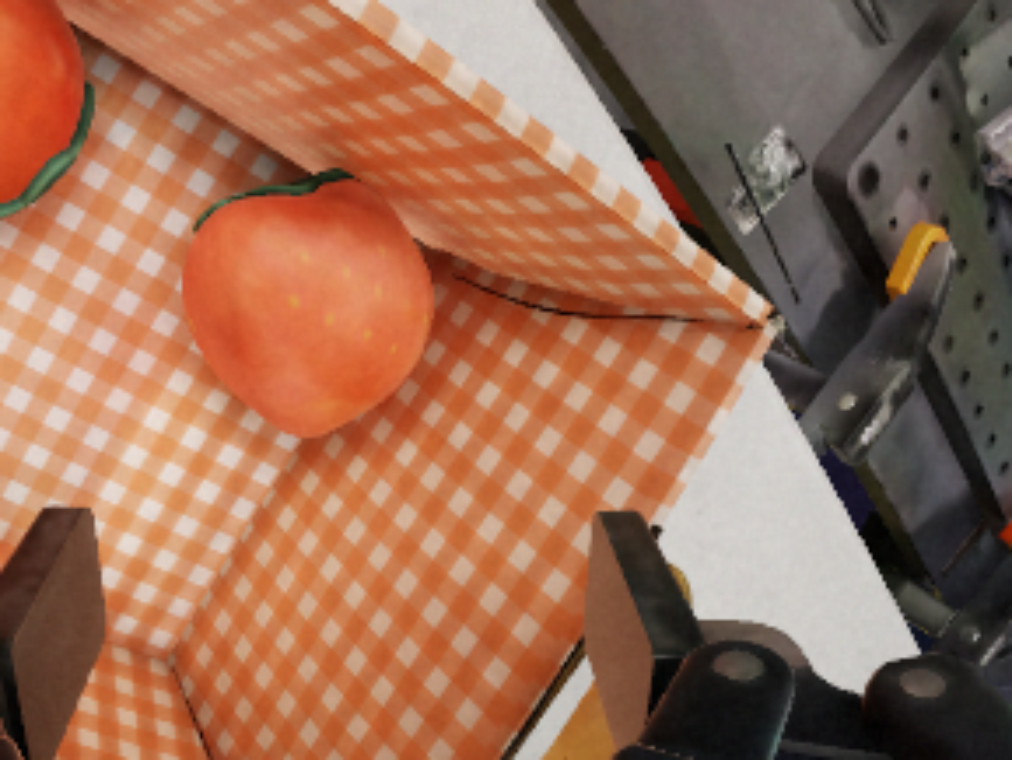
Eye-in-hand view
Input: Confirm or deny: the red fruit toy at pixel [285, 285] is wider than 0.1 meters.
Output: no
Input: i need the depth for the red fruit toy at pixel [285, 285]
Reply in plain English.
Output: The red fruit toy at pixel [285, 285] has a depth from the camera of 0.197 meters.
